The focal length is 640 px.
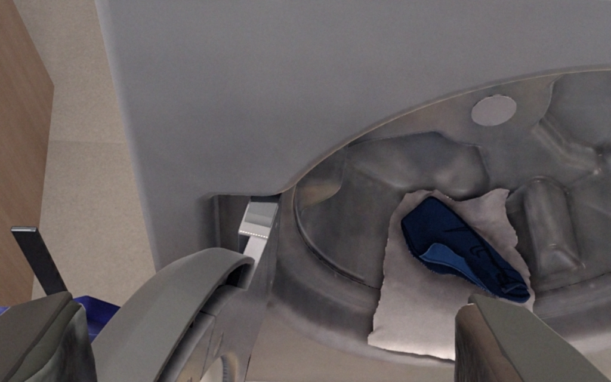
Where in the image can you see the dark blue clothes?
[446,233]

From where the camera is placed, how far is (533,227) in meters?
0.420

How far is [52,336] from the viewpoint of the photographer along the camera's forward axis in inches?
3.06

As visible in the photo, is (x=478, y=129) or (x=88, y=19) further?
(x=88, y=19)

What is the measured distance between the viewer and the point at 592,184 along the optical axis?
1.391ft

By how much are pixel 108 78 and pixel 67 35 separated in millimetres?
207

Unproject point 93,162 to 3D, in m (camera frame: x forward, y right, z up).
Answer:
(1.501, -0.497, 0.068)

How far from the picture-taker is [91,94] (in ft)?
5.336

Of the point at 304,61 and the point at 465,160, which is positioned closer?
the point at 304,61

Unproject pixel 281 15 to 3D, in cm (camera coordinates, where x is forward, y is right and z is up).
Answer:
(18.7, -0.7, 5.1)

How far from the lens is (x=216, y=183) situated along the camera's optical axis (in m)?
0.254

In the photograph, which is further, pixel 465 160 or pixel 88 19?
pixel 88 19

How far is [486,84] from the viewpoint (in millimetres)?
211

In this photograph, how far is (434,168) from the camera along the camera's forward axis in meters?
0.440

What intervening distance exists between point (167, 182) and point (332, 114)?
0.074 m

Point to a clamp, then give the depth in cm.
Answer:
(37, 261), 32.0 cm

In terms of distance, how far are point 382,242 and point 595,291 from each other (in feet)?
0.446

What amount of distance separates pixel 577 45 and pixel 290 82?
9.0 centimetres

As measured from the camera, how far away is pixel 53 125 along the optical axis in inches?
61.25
